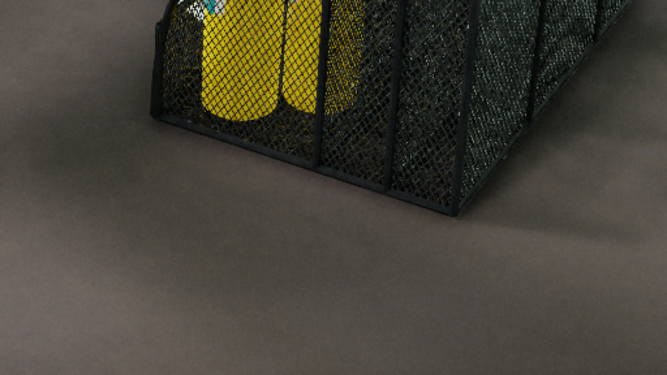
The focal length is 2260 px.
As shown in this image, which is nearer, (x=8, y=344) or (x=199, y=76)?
(x=8, y=344)

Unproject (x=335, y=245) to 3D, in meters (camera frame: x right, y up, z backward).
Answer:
(0.001, -0.021, -0.833)

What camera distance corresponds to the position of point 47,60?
3.044 feet

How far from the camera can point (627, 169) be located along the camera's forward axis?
0.885 m

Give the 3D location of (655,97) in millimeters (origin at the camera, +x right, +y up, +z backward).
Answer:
(133, 37, -931)

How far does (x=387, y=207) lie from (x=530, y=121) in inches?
3.26

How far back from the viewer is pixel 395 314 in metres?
0.801

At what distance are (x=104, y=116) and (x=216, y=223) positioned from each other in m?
0.084

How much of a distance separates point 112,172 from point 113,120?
1.43 inches

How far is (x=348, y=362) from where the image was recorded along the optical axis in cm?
77.8

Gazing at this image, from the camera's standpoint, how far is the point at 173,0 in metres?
0.859

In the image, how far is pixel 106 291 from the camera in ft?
2.635

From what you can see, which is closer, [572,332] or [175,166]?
[572,332]

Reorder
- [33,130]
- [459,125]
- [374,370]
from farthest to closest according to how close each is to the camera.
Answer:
[33,130] → [459,125] → [374,370]

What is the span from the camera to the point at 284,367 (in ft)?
2.537

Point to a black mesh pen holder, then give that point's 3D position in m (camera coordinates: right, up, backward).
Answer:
[401, 65], at (0.025, 0.045, -0.828)

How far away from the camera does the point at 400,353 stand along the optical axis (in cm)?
78.3

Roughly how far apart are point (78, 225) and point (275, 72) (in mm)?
95
